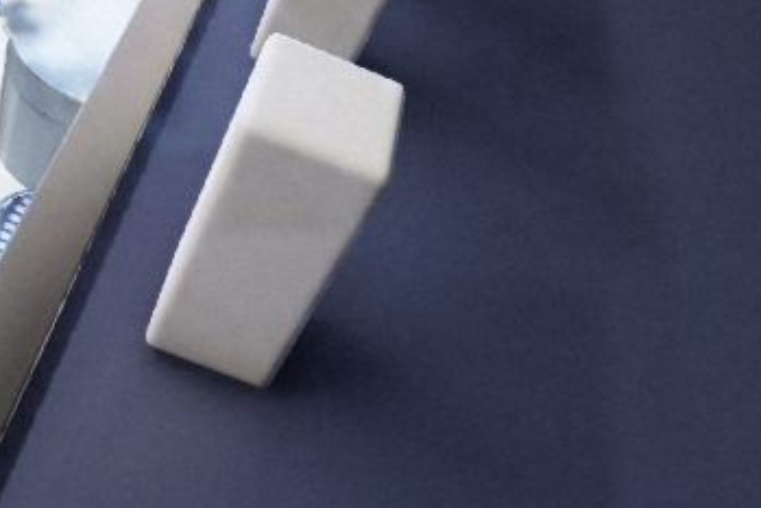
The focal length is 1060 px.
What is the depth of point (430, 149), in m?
0.364
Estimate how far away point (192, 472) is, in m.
0.247
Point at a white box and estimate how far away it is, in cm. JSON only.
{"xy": [284, 195], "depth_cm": 22.2}
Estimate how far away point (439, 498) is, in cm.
26.6
